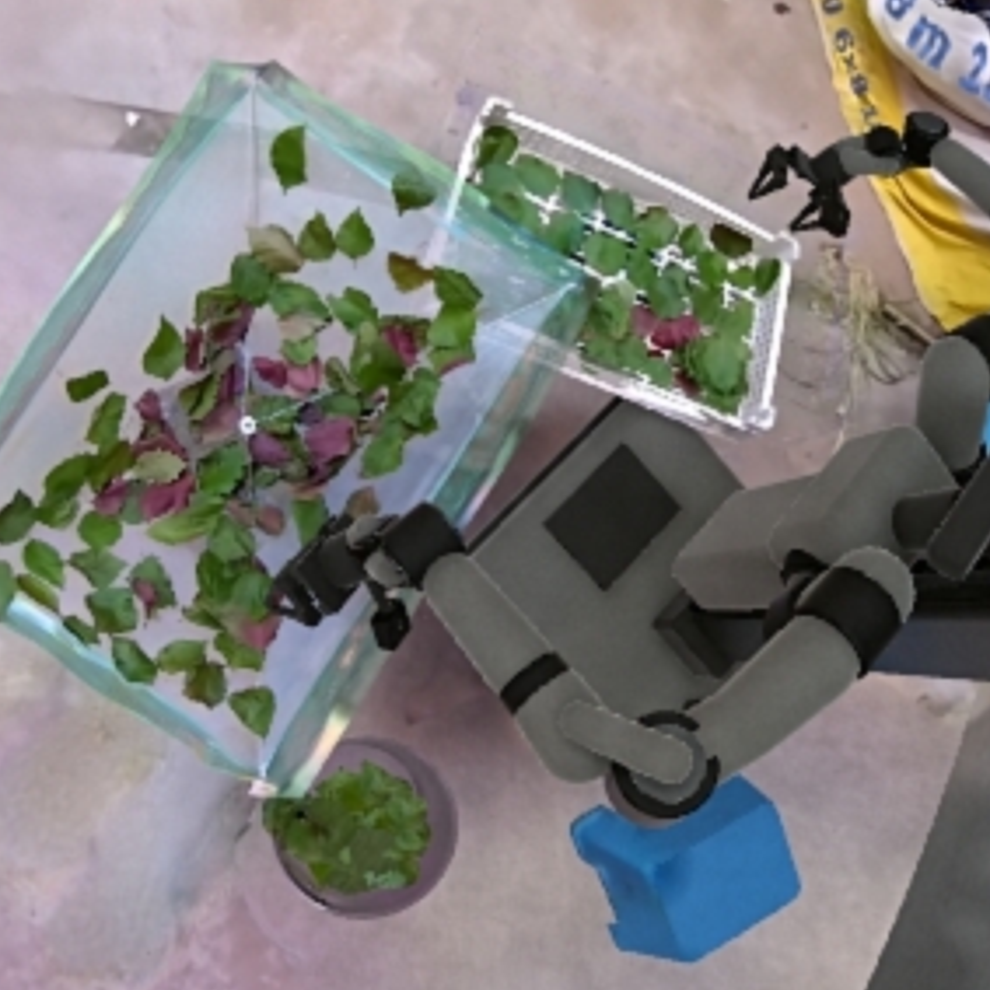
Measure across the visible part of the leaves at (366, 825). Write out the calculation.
True size ~ 23.8 cm
Opposite edges: (280, 837), (426, 818)
Apparent size = sqrt((426 - 280)**2 + (837 - 818)**2) = 147 px
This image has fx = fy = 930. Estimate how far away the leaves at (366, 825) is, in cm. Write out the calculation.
Depth = focal length * true size / apparent size = 930 * 23.8 / 147 = 150.6 cm
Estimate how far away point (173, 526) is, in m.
1.231
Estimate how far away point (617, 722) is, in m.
0.706
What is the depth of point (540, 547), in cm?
143.8
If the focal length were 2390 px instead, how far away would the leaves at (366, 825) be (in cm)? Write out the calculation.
Depth = focal length * true size / apparent size = 2390 * 23.8 / 147 = 387.0 cm
